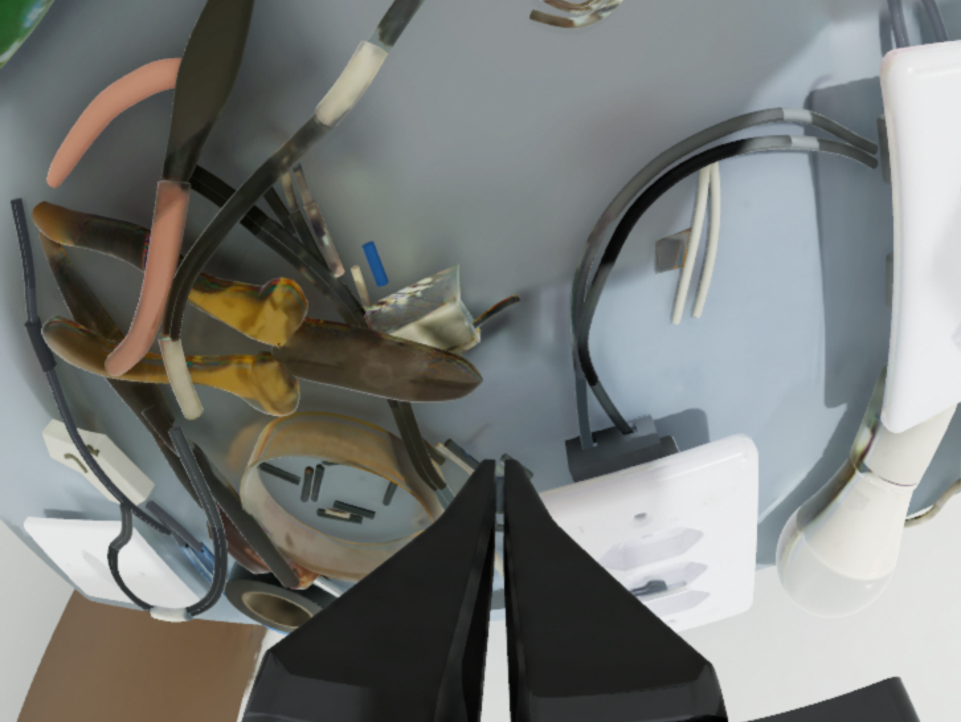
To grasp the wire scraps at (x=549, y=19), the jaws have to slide right.
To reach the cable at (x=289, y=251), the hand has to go left.
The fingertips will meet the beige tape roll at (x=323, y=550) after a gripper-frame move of 0.081 m left, 0.089 m down and 0.046 m forward.
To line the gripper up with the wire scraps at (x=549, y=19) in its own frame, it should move 0.011 m right and 0.104 m up.
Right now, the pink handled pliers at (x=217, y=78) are 0.122 m from the gripper tips.
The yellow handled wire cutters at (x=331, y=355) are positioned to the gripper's left.
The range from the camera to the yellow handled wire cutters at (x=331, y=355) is 0.128 m.
